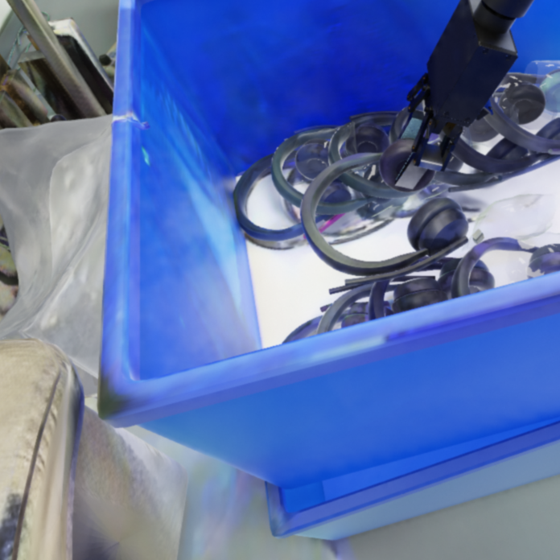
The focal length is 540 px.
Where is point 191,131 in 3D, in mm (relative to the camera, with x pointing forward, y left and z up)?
(704, 114, 197)

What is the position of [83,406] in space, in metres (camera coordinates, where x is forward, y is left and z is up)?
(0.598, 0.197, -0.124)

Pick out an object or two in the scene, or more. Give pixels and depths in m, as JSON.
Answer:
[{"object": "dark headphones", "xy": [445, 232], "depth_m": 0.558}]

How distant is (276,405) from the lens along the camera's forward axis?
0.38m

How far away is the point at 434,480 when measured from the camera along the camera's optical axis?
24.12 inches

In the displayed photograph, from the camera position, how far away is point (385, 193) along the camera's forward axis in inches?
28.48

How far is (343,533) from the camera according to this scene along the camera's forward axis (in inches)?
34.41

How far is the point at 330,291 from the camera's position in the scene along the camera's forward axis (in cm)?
68.7

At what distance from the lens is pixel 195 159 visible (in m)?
0.68

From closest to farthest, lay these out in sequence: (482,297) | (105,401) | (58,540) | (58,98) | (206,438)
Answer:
1. (482,297)
2. (105,401)
3. (206,438)
4. (58,540)
5. (58,98)

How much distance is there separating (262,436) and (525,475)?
561 millimetres

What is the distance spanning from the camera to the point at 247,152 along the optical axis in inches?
33.86

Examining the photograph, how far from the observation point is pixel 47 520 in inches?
21.39

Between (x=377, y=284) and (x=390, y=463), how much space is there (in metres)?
0.47

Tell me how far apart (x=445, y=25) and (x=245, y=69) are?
29.1 cm

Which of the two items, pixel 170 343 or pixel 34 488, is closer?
pixel 170 343

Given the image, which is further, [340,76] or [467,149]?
[340,76]

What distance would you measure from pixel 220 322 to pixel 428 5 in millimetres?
501
